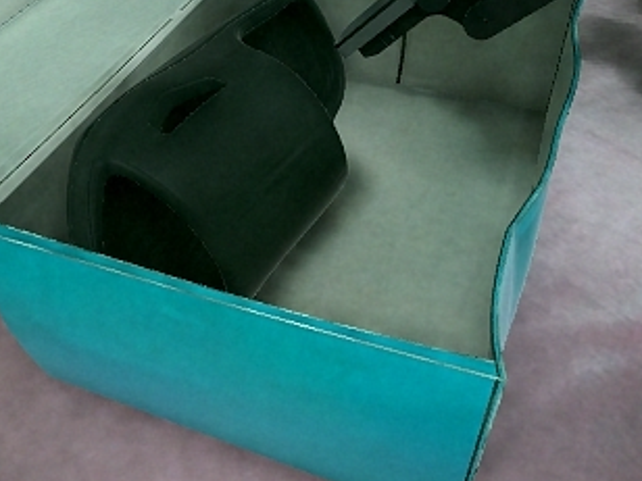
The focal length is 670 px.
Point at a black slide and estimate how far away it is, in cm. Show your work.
Location: (274, 148)
Edges: (142, 79), (314, 221)
Span in pixels = √((314 - 142)² + (221 - 79)²) = 223 px
Actual span ≈ 10.4 cm
Depth = focal length · actual span / span in pixels = 670 · 10.4 / 223 = 31.2 cm
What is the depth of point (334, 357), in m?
0.207
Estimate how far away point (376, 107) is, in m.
0.446
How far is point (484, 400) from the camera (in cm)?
19.5
